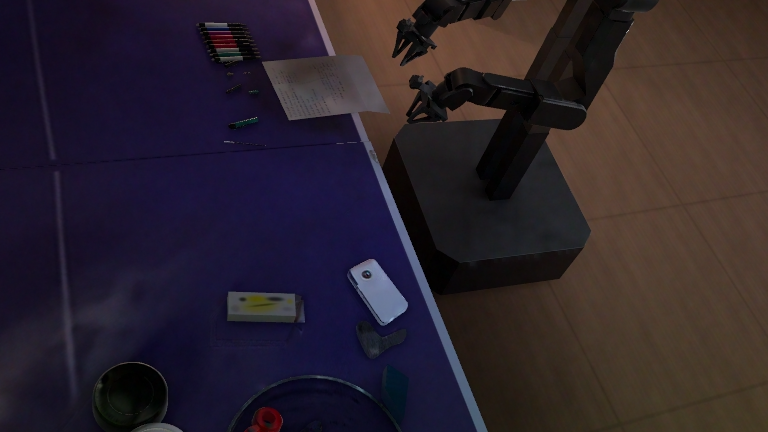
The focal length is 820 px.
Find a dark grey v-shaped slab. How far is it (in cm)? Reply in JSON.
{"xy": [378, 346], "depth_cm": 177.6}
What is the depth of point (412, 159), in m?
2.867
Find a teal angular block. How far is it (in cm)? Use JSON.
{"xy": [392, 376], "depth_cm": 170.5}
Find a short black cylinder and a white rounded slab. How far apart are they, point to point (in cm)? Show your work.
Short black cylinder: at (138, 396), depth ≈ 154.1 cm
White rounded slab: at (361, 274), depth ≈ 186.7 cm
Difference in the image plane ≈ 46.2 cm
Depth difference = 186.7 - 154.1 = 32.6 cm
Total distance = √(difference in the image plane² + depth difference²) = √(46.2² + 32.6²) = 56.5 cm
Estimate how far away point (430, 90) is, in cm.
206.6
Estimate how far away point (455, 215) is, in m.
2.763
